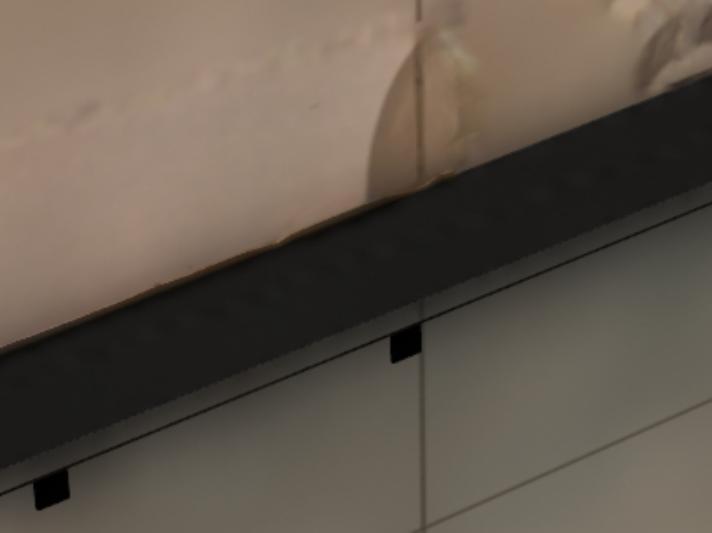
The depth of the point at <177, 198> is 2.0 m.
Measured point to point, the point at <177, 198> and the point at <251, 456> are 0.2 m apart.
Measured from the camera, the point at <473, 366> is 2.2 m away.
